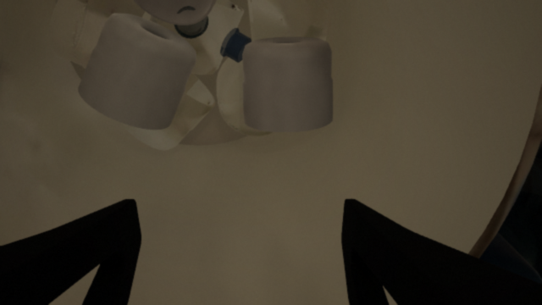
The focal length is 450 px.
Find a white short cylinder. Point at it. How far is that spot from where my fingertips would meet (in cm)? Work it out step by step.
Where the fingertips would meet: at (241, 218), depth ≈ 12.6 cm
White short cylinder: at (129, 68), depth ≈ 25.5 cm
Forward = object depth − fingertip depth = 25.5 − 12.6 = 12.9 cm
Right of the fingertips ≈ -7.2 cm
Down from the fingertips ≈ -6.6 cm
Total distance = √(forward² + right² + down²) = √(12.9² + (-7.2)² + (-6.6)²) = 16.2 cm
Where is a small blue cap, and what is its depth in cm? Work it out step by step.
Pixel: (235, 39)
Edge pixels: (228, 57), (241, 33)
Span in pixels = √((241 − 228)² + (57 − 33)²) = 27 px
Real span ≈ 1.9 cm
Distance from the camera = focal length × real span / span in pixels = 450 × 1.9 / 27 = 31.7 cm
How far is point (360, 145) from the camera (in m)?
0.252
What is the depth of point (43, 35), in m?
0.316
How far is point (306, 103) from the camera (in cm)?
27.7
